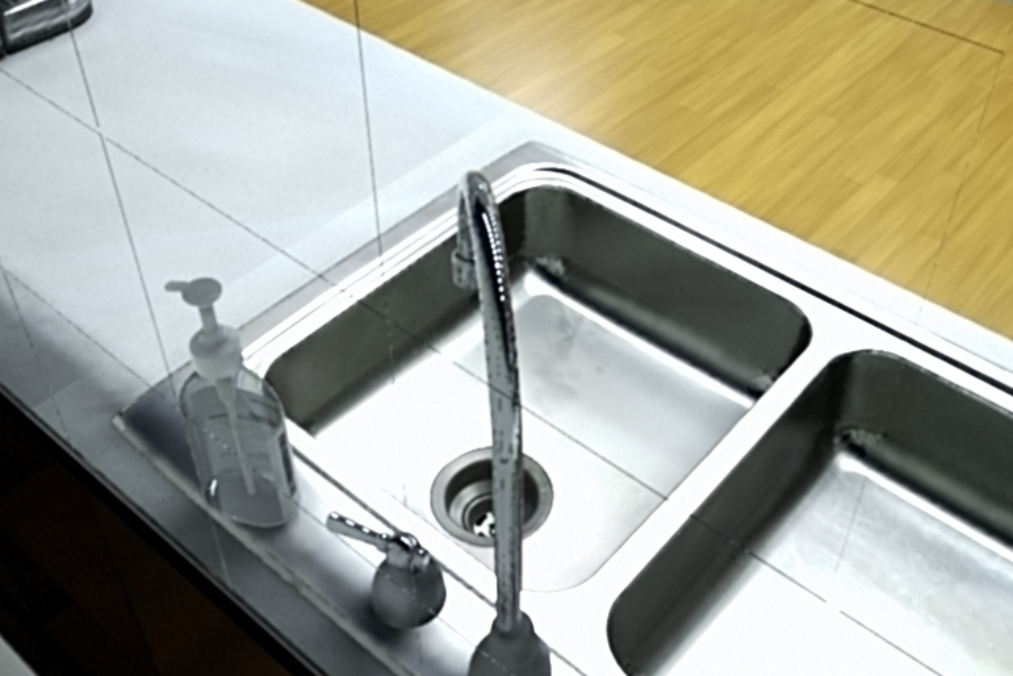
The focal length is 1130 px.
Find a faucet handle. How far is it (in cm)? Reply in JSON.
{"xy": [343, 524], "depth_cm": 79.2}
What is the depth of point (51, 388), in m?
0.969
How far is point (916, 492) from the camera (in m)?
1.051
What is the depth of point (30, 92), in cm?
132.1
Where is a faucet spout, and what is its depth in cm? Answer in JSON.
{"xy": [482, 246], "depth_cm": 60.6}
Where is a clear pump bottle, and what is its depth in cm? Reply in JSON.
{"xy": [209, 347], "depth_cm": 75.6}
